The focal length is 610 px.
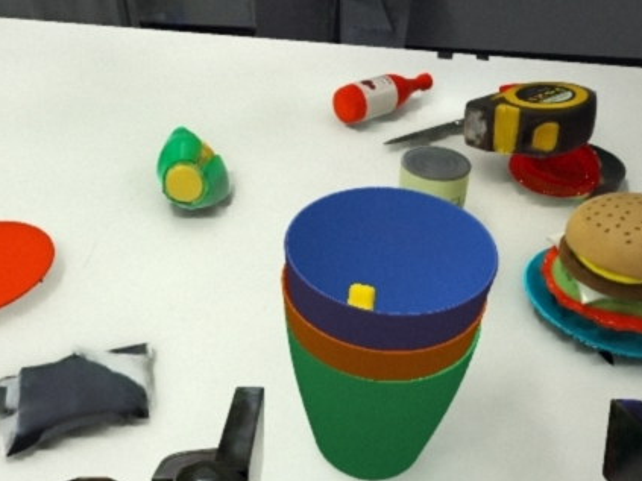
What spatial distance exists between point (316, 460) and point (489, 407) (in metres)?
0.092

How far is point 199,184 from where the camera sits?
1.372 feet

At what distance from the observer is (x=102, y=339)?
0.334 metres

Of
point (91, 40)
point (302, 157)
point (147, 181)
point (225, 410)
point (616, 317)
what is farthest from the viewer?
point (91, 40)

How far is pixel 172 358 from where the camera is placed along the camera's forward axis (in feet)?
1.065

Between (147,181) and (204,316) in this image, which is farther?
(147,181)

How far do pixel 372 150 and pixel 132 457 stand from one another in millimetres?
330

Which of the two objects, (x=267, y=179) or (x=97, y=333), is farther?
(x=267, y=179)

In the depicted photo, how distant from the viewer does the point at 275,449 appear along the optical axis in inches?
11.13

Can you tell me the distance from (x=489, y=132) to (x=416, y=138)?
0.091 m

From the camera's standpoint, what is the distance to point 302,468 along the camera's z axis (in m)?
0.276

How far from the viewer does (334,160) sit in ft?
1.665

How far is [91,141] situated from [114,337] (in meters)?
0.249

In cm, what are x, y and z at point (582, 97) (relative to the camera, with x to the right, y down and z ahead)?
(18.7, -10.3, 44.6)

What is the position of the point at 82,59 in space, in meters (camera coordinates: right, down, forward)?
(-0.274, -0.208, 0.682)

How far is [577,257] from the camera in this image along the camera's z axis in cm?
33.7

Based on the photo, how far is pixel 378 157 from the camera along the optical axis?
514 millimetres
